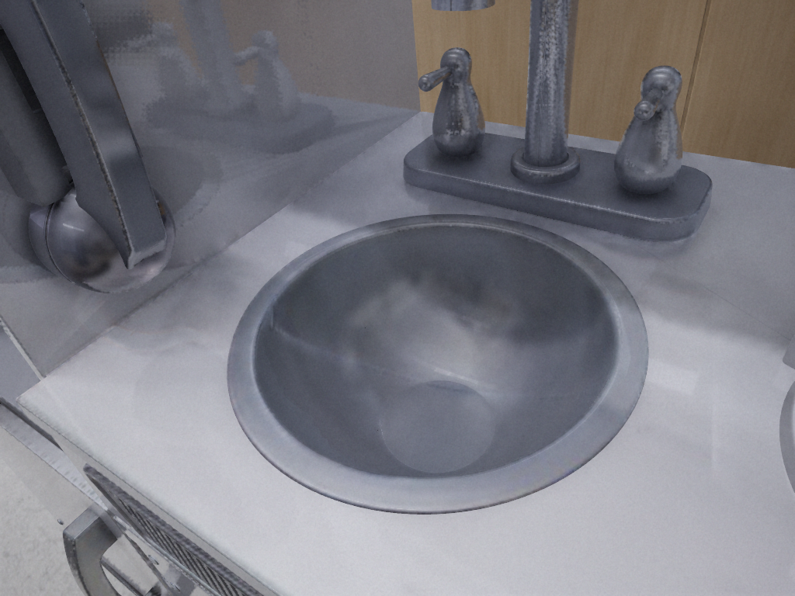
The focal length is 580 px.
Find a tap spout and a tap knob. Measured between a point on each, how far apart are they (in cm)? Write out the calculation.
Tap spout: at (554, 29), depth: about 24.1 cm
Tap knob: at (660, 150), depth: about 24.6 cm
Difference in the image plane: about 6.8 cm
Depth difference = 24.6 - 24.1 = 0.5 cm
Straight-line distance = sqrt(difference in the image plane^2 + depth difference^2) = sqrt(6.8^2 + 0.5^2) = 6.8 cm
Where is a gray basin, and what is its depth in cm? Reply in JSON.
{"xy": [475, 355], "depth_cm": 28.6}
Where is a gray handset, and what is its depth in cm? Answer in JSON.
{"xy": [78, 101], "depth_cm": 16.3}
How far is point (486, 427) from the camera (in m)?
0.261
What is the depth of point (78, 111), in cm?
16.5
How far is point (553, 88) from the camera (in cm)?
25.7
